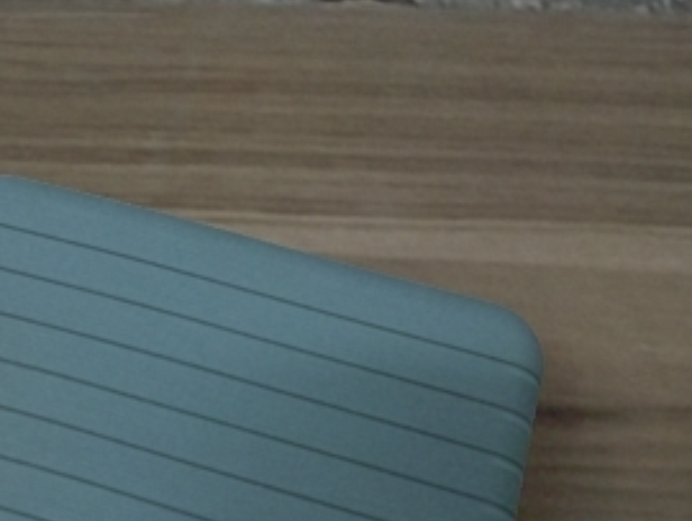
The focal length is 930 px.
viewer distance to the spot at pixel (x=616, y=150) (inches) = 9.8
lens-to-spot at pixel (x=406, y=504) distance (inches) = 6.0
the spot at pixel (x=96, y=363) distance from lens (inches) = 6.1
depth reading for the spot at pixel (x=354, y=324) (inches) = 6.6
